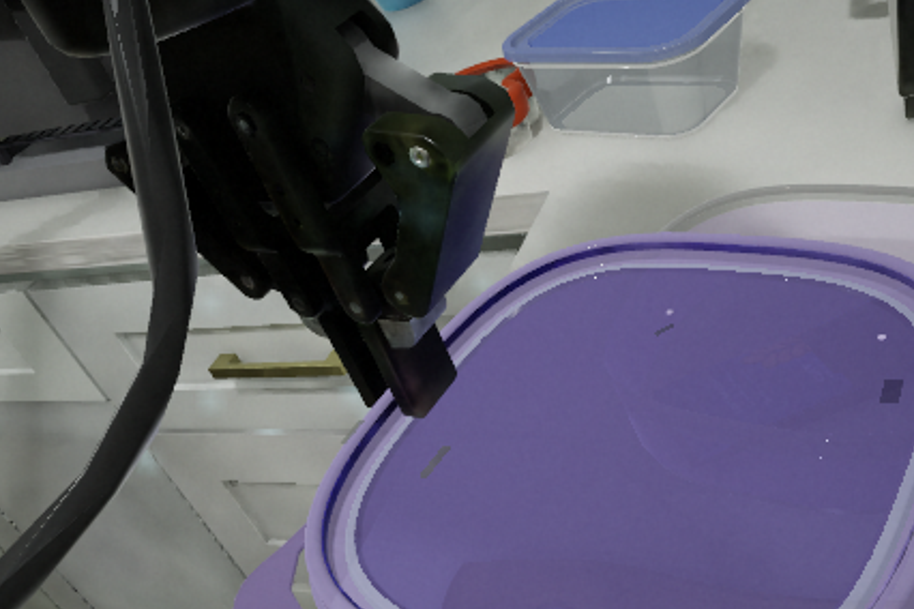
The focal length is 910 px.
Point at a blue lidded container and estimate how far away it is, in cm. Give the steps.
Pixel: (634, 112)
Opposite edges: (542, 113), (740, 64)
Apparent size = √((740 - 542)² + (113 - 64)²) = 204 px
Actual size ≈ 13.8 cm
Depth = focal length × actual size / apparent size = 910 × 13.8 / 204 = 61.6 cm
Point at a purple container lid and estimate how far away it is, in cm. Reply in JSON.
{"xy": [702, 500], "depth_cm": 21.8}
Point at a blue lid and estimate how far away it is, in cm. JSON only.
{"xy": [580, 24], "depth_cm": 63.4}
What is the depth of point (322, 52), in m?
0.190
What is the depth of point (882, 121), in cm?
54.0
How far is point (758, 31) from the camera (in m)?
0.695
